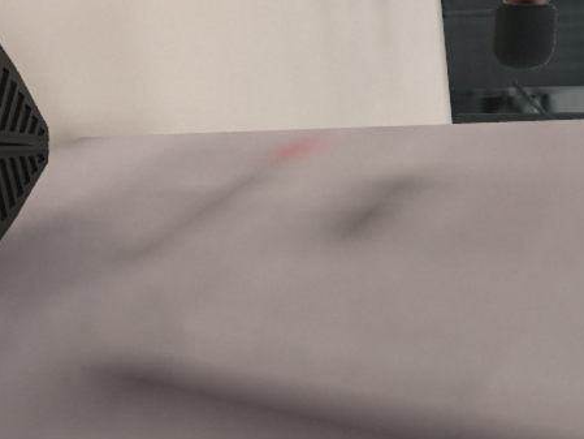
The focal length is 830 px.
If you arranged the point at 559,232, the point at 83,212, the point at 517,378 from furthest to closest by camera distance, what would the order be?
1. the point at 83,212
2. the point at 559,232
3. the point at 517,378

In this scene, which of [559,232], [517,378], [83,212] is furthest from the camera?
[83,212]

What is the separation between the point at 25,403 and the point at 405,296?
0.197ft

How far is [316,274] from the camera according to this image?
0.14m

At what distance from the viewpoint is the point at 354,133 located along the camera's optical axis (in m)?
0.21

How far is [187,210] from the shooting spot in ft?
0.61

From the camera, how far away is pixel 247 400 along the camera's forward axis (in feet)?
0.38

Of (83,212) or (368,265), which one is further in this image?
(83,212)

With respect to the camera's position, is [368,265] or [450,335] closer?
[450,335]

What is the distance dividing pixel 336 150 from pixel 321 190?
0.087ft

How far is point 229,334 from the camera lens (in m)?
0.13

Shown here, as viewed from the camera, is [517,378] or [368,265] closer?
[517,378]

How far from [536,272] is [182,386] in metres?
0.06

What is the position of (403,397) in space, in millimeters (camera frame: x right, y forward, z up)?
(14, 108, -23)

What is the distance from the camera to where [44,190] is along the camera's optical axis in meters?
0.22

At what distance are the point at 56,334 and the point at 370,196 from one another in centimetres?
6.8

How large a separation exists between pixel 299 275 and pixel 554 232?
1.73 inches

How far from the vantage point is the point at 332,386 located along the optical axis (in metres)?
0.11

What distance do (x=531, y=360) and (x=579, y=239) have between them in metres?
0.04

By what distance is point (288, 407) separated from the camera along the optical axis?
0.365 feet

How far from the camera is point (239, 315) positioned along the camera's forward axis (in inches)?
5.38

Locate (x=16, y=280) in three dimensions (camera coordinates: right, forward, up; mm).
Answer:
(-56, 169, -12)

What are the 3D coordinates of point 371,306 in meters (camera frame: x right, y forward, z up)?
(0.012, 0.131, -0.014)
